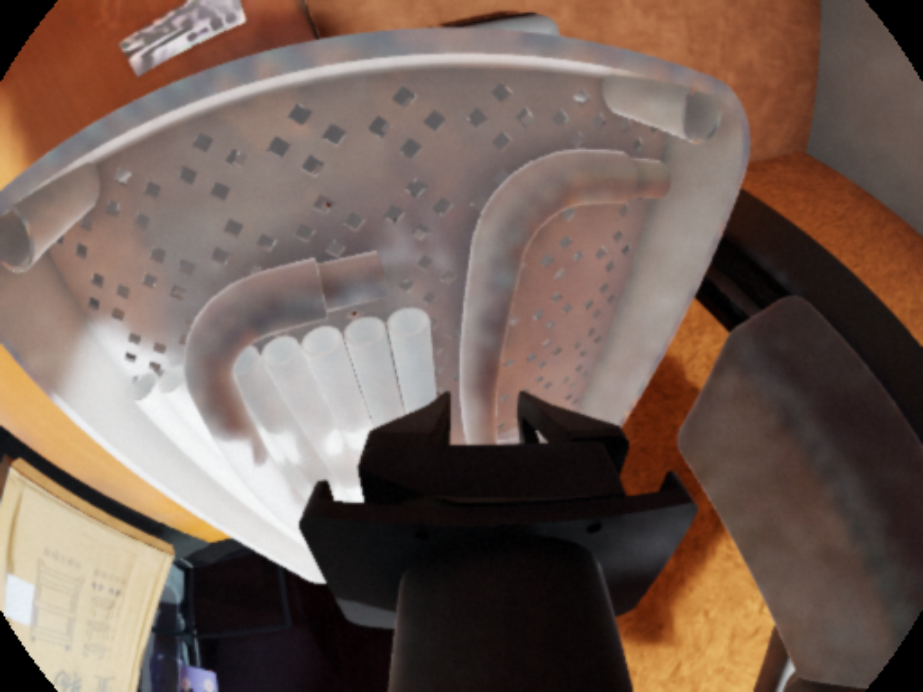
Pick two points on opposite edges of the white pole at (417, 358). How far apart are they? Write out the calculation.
Physical size ≈ 1.7 cm
Edges: (394, 363), (432, 355)
Size in the image = √((432 − 394)² + (363 − 355)²) = 39 px
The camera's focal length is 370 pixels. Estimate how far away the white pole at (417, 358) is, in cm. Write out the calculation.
Distance from the camera = focal length × physical size ÷ size in the image = 370 × 1.7 ÷ 39 = 16.1 cm
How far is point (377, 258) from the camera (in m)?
0.116
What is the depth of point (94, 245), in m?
0.082
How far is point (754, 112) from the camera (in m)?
0.967
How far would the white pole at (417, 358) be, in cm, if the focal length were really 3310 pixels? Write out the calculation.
Distance from the camera = focal length × physical size ÷ size in the image = 3310 × 1.7 ÷ 39 = 144.3 cm
